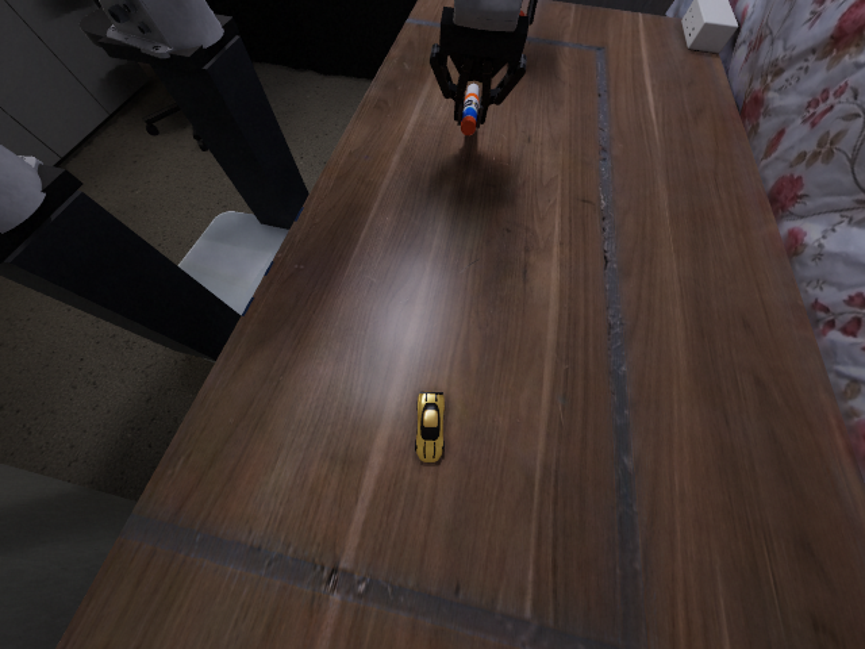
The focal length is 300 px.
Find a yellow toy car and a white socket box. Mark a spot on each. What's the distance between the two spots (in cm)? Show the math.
Yellow toy car: at (434, 436), depth ~ 31.2 cm
White socket box: at (700, 29), depth ~ 65.1 cm
Gap in the image plane ~ 96.8 cm
Depth gap = 65.1 - 31.2 = 33.9 cm
Total distance = sqrt(gap in the image plane**2 + depth gap**2) = sqrt(96.8**2 + 33.9**2) = 102.6 cm
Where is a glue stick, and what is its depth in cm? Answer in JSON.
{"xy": [468, 115], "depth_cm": 46.5}
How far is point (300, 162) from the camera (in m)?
1.729
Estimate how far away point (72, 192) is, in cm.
46.0
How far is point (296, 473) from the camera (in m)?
0.308
